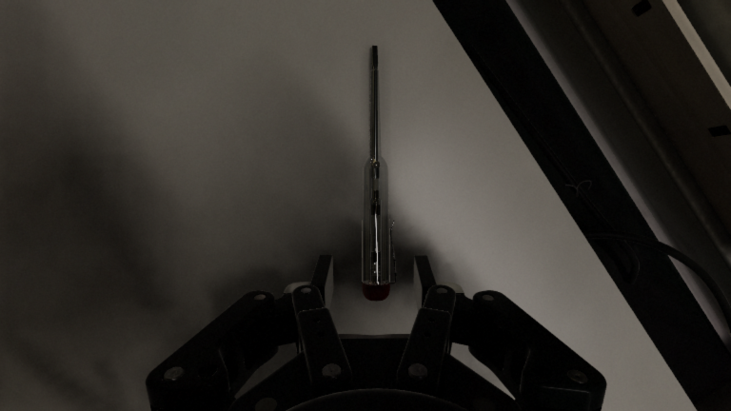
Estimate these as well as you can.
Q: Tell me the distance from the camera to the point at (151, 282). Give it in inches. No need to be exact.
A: 9
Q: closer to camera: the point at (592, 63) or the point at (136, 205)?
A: point at (136, 205)
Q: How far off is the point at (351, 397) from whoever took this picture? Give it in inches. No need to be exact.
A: 3
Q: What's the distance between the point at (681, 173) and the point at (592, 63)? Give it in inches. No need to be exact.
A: 4
